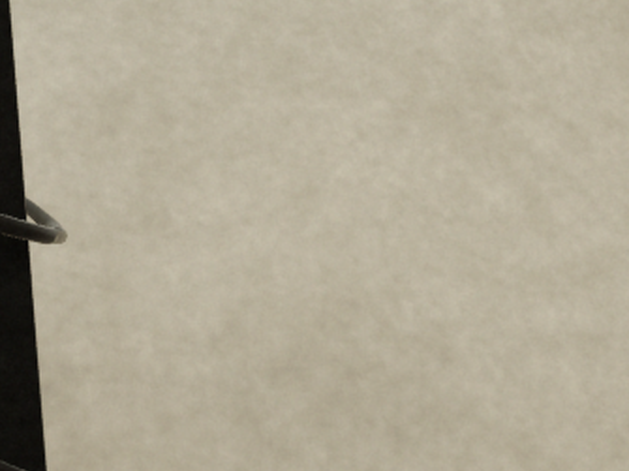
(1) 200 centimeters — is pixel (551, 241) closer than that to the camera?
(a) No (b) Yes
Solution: (b) Yes
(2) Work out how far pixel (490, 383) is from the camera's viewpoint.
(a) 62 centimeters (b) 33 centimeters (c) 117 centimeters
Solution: (c) 117 centimeters
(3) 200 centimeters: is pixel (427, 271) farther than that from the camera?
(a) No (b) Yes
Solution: (a) No
